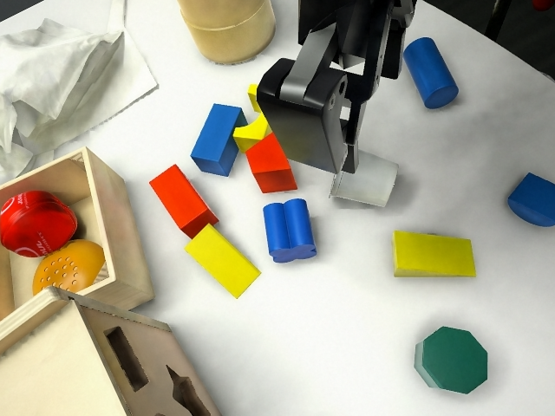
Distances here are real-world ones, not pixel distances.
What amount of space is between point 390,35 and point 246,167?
189mm

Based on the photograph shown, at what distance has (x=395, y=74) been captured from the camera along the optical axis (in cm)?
25.1

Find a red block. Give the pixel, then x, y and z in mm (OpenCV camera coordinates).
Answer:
[280,178], at (3, -25, 338)

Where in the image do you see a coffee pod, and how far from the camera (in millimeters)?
[367, 175], 308 millimeters

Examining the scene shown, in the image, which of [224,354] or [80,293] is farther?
[224,354]

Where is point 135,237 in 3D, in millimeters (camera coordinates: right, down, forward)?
(-128, 26, 358)

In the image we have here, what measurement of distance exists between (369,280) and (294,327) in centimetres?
7.0

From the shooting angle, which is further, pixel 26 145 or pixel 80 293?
pixel 26 145

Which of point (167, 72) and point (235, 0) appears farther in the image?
point (167, 72)

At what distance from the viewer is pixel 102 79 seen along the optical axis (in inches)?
18.05

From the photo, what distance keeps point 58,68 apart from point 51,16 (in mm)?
204

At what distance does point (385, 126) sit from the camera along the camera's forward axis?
369mm

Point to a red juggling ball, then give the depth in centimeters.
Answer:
[52,222], 33.9 centimeters

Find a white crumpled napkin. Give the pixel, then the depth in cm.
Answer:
(82, 94), 45.4 cm

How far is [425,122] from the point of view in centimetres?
36.4

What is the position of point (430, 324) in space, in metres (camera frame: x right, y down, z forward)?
(0.113, 0.086, 0.295)

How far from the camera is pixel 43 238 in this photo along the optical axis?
0.337 metres

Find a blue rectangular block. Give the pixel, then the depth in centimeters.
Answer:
(205, 154), 35.5 centimeters

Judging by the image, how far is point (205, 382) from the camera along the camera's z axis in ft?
1.002

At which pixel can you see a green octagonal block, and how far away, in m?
[466, 367], 0.244 m

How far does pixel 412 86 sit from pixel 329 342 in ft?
0.821

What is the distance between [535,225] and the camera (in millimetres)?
310

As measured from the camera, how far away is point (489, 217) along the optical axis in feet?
1.047
